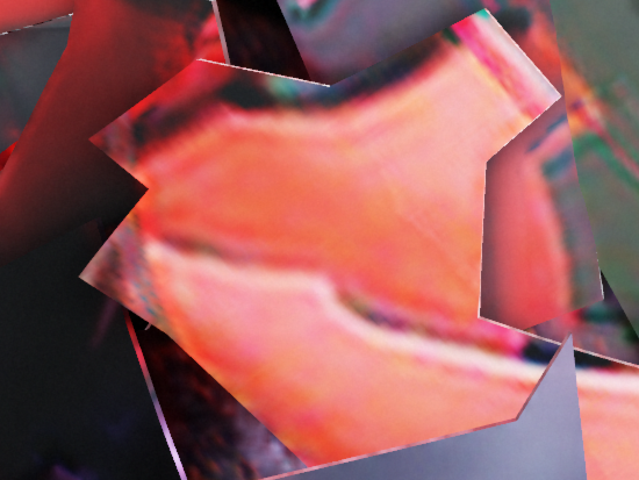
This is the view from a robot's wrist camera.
distance camera to pixel [122, 174] - 185 millimeters
distance camera to pixel [486, 106] - 189 millimeters
range to pixel [288, 116] - 175 millimeters
sensor-to-pixel [213, 372] distance - 180 millimeters
pixel [8, 406] range from camera - 186 millimeters
lens-to-pixel [453, 124] distance - 187 millimeters
pixel [614, 477] camera depth - 209 millimeters
